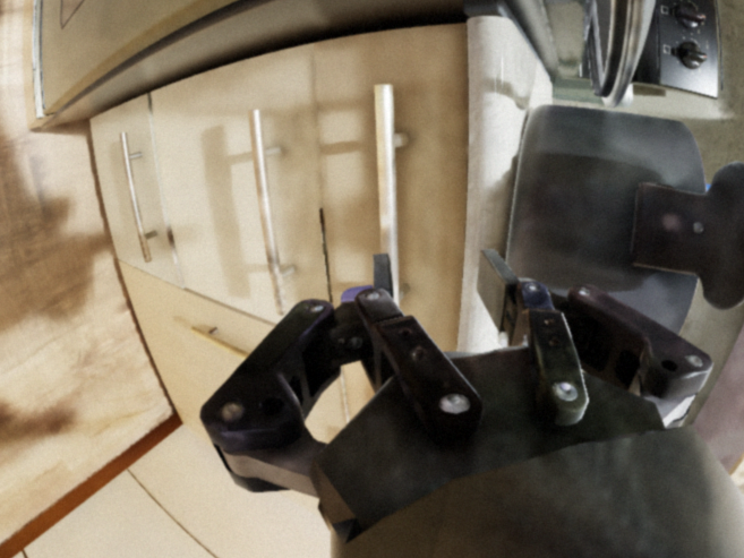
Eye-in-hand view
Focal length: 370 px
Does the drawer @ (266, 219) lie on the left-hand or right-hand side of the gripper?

left

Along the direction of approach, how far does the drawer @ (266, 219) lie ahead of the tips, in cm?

15.9cm

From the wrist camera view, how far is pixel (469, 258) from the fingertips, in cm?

7.9cm

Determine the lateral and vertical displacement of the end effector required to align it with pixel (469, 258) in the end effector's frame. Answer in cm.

3.7cm to the right, 2.3cm down

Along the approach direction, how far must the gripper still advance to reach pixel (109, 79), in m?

0.195m

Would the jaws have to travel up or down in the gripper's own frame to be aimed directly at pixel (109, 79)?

up

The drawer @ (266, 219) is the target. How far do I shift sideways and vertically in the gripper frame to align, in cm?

12.1cm to the left, 2.2cm down

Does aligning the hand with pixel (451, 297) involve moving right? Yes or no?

yes

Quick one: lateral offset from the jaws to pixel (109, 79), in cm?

30.7cm to the left

